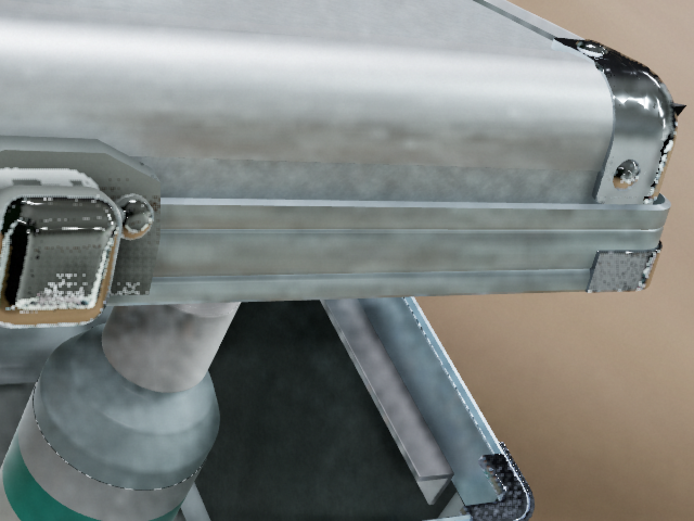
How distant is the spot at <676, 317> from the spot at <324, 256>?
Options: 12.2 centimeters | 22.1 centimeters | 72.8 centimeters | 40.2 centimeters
40.2 centimeters

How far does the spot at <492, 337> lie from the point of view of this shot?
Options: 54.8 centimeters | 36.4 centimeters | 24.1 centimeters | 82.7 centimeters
54.8 centimeters

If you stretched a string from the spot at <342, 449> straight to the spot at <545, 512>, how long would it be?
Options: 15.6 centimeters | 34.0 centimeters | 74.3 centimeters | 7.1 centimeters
15.6 centimeters

